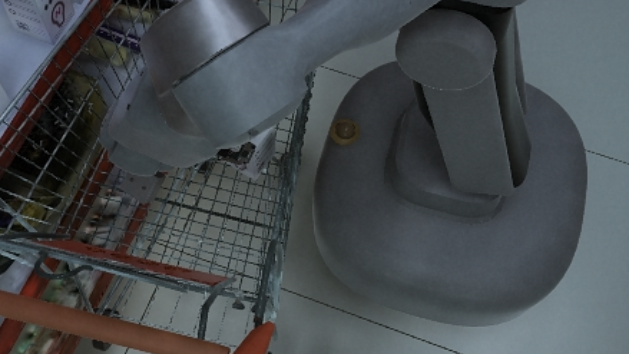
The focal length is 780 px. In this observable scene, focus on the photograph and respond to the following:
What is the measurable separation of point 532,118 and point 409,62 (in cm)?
63.8

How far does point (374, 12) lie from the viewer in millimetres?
619

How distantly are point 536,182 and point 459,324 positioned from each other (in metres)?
0.341

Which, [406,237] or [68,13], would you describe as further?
[406,237]

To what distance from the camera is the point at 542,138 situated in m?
1.665

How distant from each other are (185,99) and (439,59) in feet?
2.037

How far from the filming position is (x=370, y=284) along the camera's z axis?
5.246ft

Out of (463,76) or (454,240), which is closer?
(463,76)

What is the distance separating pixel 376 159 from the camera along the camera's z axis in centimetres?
162.4

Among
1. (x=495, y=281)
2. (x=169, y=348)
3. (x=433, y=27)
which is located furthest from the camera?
(x=495, y=281)

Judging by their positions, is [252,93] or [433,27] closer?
[252,93]

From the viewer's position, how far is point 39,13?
1072mm

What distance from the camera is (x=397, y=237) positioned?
61.15 inches

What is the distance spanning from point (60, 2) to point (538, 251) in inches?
39.53

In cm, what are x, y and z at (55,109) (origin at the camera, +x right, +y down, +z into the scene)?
(-46.1, -12.0, 136.7)

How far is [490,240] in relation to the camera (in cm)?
155.7

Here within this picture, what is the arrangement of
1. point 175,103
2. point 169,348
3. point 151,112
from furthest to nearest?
point 169,348 > point 151,112 > point 175,103

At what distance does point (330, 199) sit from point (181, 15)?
3.513ft

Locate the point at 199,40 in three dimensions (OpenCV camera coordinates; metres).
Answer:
(-0.081, -0.096, 0.546)

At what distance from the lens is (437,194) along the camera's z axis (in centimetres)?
151.7

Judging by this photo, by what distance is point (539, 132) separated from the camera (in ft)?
5.482

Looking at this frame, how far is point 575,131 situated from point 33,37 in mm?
1131

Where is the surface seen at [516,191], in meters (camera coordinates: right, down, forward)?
(0.411, 0.029, 1.605)
